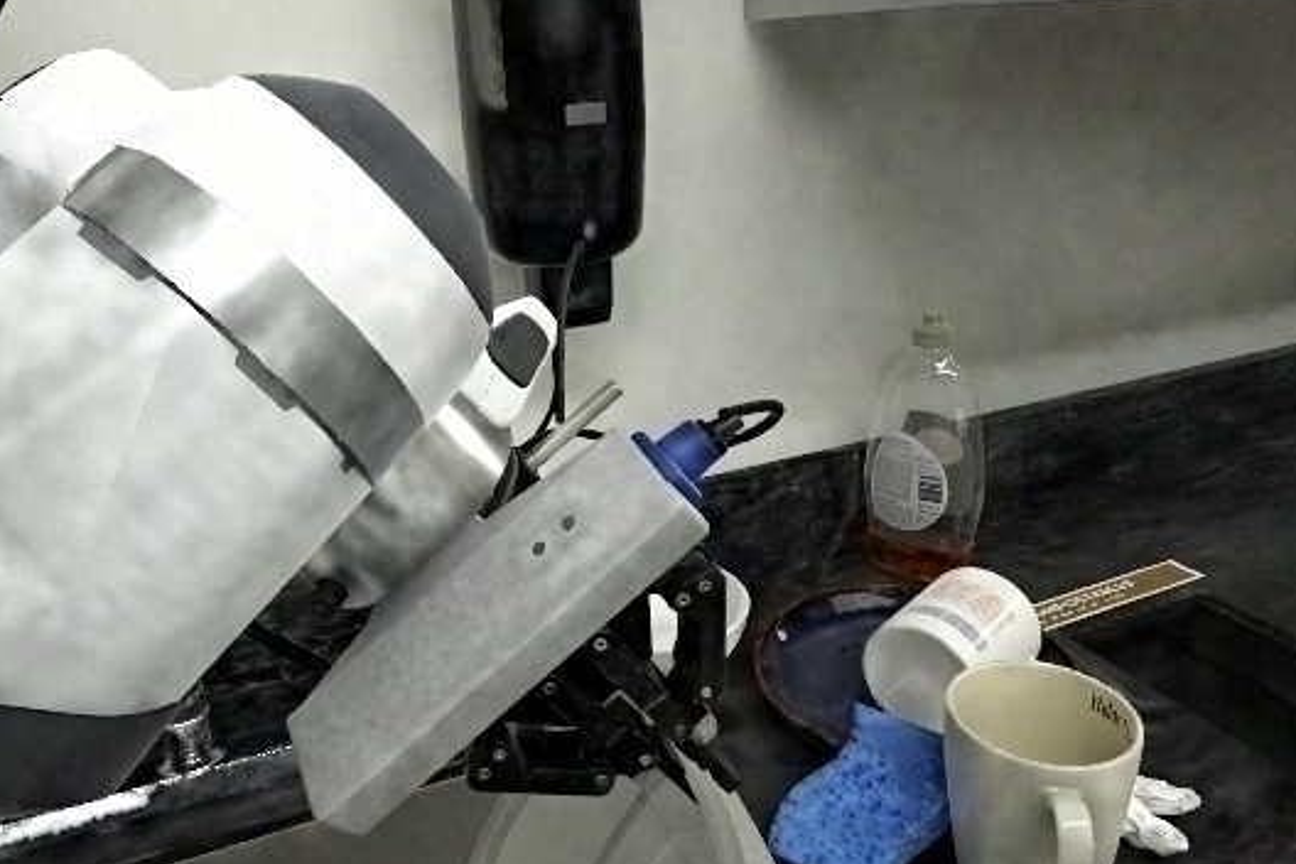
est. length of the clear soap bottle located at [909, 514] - 198 mm
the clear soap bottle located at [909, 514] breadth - 95 mm
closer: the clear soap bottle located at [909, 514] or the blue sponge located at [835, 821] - the blue sponge
